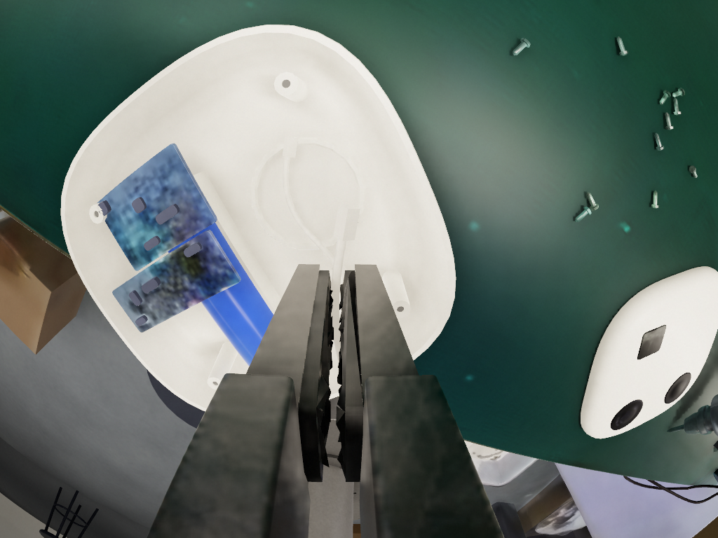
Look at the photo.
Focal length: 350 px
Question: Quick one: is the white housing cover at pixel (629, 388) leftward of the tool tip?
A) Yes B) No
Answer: B)

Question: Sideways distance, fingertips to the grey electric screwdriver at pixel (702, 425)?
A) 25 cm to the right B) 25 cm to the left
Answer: A)

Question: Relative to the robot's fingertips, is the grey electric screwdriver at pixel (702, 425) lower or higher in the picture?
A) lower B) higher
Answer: A)

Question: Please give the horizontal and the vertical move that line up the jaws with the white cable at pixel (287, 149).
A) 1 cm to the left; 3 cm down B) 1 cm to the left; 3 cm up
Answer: B)

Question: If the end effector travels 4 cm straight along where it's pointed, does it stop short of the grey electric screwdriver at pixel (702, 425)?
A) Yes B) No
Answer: B)

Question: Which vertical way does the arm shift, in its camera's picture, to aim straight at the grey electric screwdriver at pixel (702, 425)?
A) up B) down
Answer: B)

